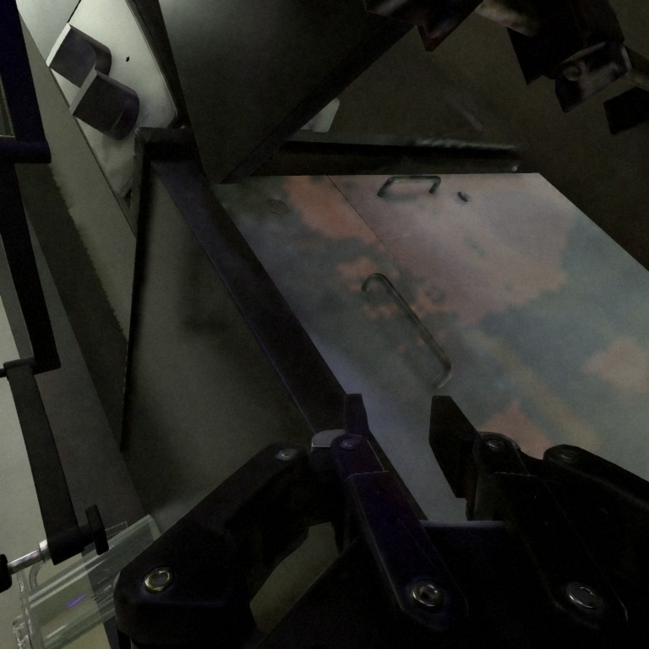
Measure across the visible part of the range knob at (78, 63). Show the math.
Physical size: about 4.6 cm
Edges: (68, 81), (93, 39)
Size in the image = sqrt((93 - 68)^2 + (81 - 39)^2) = 49 px
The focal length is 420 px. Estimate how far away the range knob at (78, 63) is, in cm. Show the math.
Distance = focal length * physical size / size in the image = 420 * 4.6 / 49 = 39.4 cm
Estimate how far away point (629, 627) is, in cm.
6.9
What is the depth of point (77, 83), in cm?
40.4
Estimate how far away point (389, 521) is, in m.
0.085
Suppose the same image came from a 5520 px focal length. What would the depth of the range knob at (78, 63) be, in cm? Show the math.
Distance = focal length * physical size / size in the image = 5520 * 4.6 / 49 = 518.2 cm
